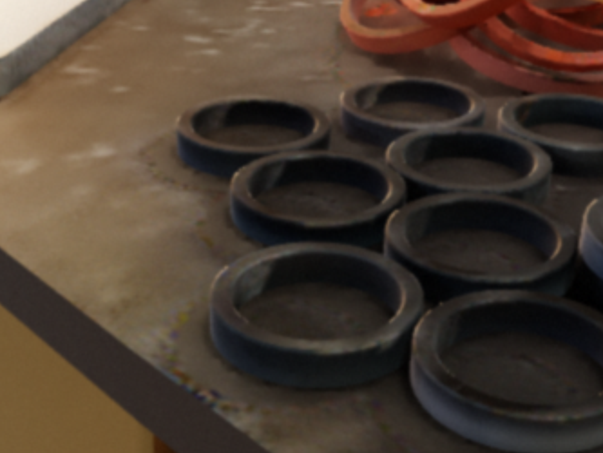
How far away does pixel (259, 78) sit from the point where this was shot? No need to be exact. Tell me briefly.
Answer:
Pixel (259, 78) is at a depth of 8 inches.
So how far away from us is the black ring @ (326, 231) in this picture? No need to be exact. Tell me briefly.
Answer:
The depth of the black ring @ (326, 231) is 6 inches.
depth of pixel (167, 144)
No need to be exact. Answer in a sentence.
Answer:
From the look of it, pixel (167, 144) is 7 inches from the camera.
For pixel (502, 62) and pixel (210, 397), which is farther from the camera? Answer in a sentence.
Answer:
Seen from the camera, of pixel (502, 62) and pixel (210, 397) the further one is pixel (502, 62).
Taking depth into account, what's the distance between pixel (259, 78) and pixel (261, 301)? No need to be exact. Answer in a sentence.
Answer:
Taking depth into account, pixel (259, 78) and pixel (261, 301) are 3 inches apart.
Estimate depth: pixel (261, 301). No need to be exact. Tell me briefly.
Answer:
The scene depth at pixel (261, 301) is 5 inches.
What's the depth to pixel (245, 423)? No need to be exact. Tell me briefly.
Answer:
Along the camera's viewing axis, pixel (245, 423) is 4 inches out.
